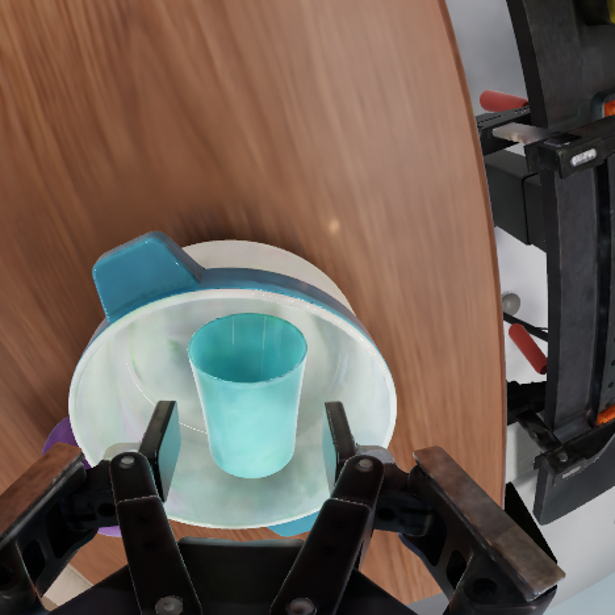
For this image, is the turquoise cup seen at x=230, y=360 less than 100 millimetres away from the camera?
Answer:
nope
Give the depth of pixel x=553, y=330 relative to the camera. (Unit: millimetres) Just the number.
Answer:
325
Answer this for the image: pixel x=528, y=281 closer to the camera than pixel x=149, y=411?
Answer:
nope
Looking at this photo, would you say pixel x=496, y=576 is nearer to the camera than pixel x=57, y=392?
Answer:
yep
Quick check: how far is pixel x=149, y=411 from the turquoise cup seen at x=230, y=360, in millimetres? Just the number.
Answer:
54
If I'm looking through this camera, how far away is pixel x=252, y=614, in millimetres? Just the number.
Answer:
83
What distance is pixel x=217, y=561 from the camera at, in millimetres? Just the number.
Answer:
96
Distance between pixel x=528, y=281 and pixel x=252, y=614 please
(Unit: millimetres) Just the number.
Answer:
1263
